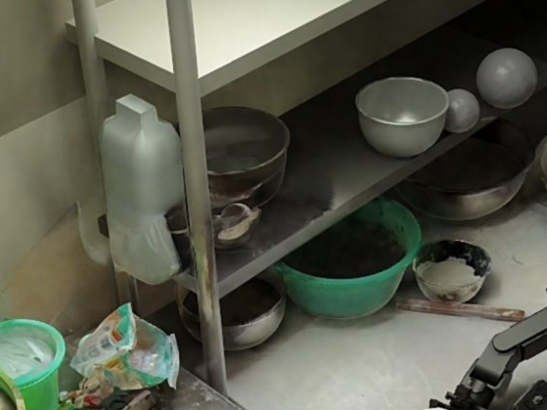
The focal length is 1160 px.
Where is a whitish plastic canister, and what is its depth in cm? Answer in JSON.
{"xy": [151, 194], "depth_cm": 217.1}
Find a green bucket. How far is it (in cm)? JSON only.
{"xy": [32, 393], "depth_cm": 222.1}
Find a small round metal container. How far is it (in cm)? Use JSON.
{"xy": [444, 295], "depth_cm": 266.6}
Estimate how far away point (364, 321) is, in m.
2.676
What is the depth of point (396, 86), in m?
2.691
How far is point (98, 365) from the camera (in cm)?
224.3
